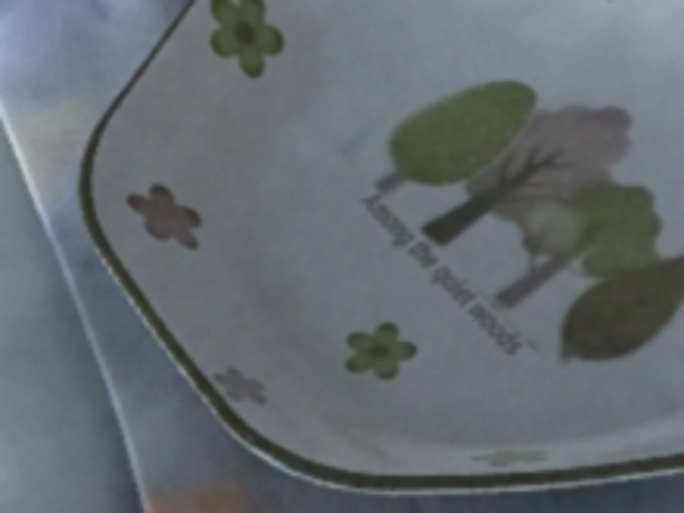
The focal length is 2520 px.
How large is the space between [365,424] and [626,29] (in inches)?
5.39

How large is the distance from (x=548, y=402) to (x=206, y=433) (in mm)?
80

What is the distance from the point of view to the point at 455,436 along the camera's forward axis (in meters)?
0.57

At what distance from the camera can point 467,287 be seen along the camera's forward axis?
60.2 cm

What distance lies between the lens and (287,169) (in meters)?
0.63

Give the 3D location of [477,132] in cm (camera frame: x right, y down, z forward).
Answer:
(3.4, -3.1, 63.2)

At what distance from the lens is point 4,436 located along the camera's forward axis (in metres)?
0.61

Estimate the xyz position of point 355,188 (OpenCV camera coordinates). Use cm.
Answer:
(0.3, -1.7, 62.6)

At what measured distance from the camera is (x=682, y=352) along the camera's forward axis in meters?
0.58

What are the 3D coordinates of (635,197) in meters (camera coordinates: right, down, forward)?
(0.071, -0.014, 0.612)

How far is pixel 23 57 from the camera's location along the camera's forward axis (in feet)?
2.25

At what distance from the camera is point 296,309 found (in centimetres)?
60.4

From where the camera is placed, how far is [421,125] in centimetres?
63.6

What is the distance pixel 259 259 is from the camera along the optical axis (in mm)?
613
